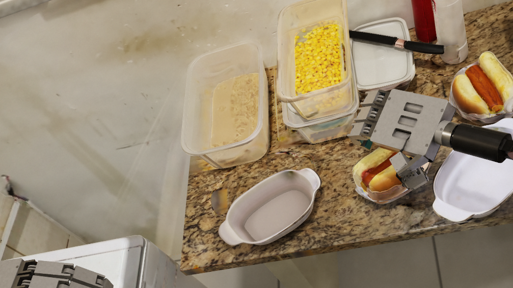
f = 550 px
* **the white oval dish at 266,212 measured length:** 24 centimetres.
* **estimated depth of the hot dog at 475,108:** 108 centimetres.
* **3D dist the white oval dish at 266,212 to the hot dog at 475,108:** 48 centimetres.
